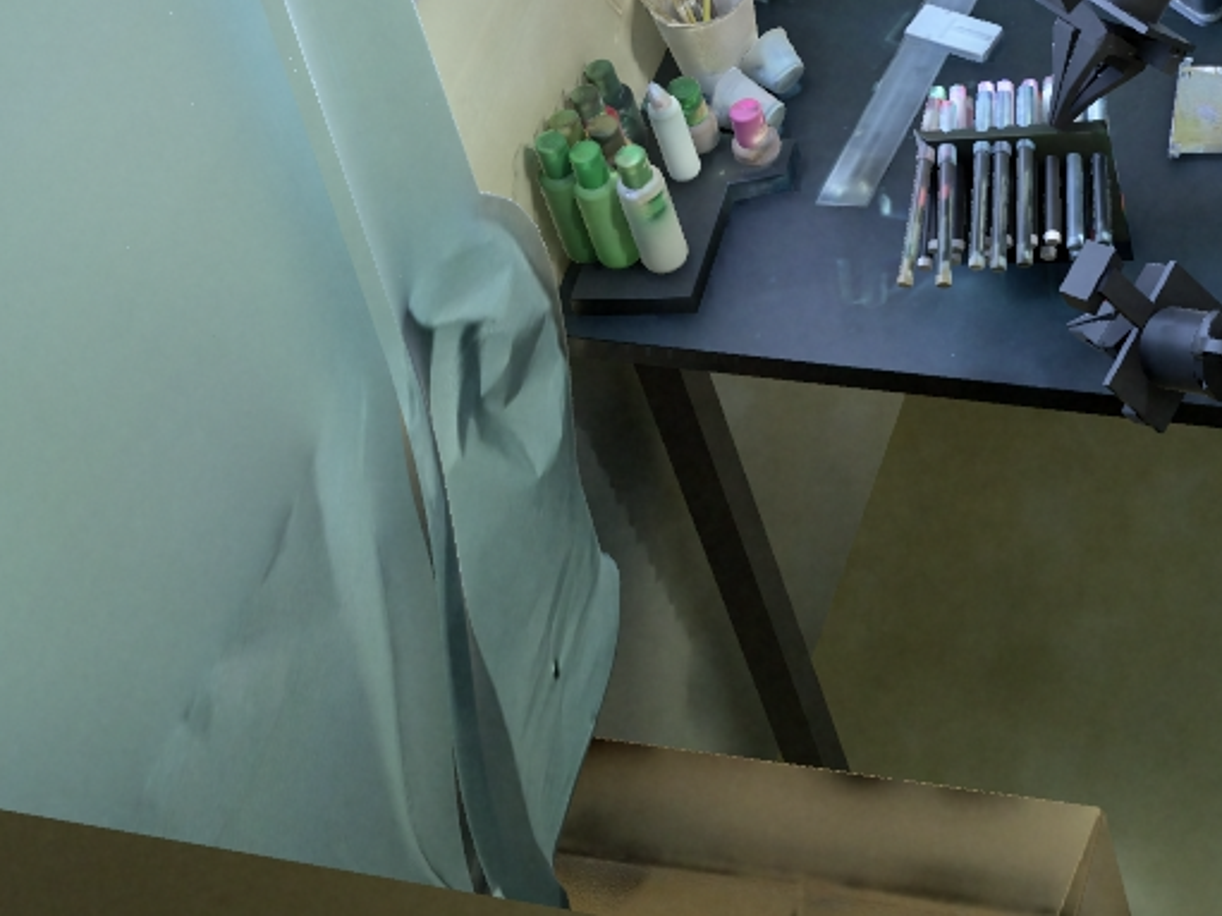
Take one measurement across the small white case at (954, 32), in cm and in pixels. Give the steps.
Real size ≈ 7.5 cm
Edge pixels: (913, 20), (997, 46)
Size in pixels = √((997 − 913)² + (46 − 20)²) = 88 px
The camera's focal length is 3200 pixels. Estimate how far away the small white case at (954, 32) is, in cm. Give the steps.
Distance = focal length × real size / size in pixels = 3200 × 7.5 / 88 = 272.7 cm
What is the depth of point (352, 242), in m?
2.025
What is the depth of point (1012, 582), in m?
3.154
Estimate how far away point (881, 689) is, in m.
3.102
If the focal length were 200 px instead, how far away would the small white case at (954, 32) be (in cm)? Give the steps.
Distance = focal length × real size / size in pixels = 200 × 7.5 / 88 = 17.0 cm
